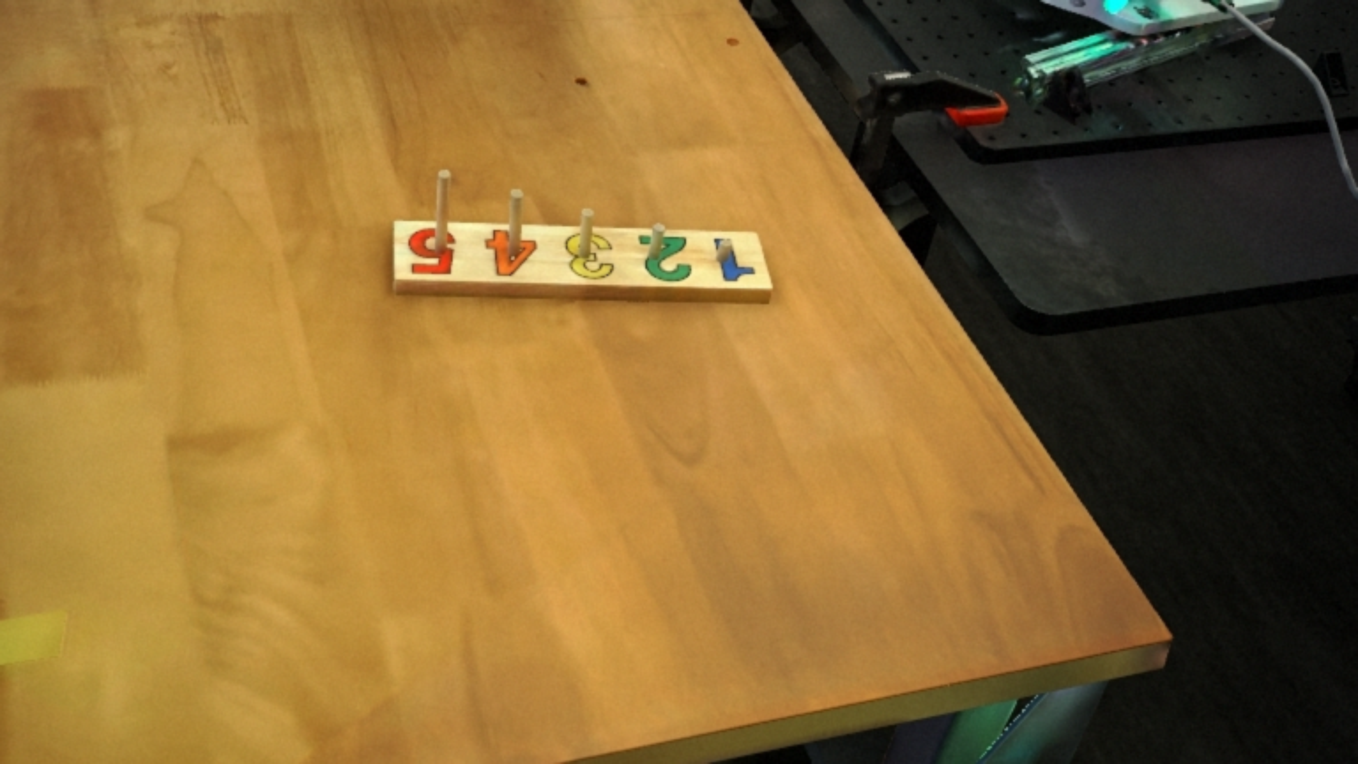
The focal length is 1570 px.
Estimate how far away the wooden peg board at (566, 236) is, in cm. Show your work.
True size: about 21.5 cm
Opposite edges: (392, 232), (760, 241)
Size in the image = sqrt((760 - 392)^2 + (241 - 232)^2) = 368 px
Depth = focal length * true size / size in the image = 1570 * 21.5 / 368 = 91.7 cm
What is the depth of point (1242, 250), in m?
1.017
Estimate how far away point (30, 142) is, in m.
0.920
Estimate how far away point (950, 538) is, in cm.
79.0
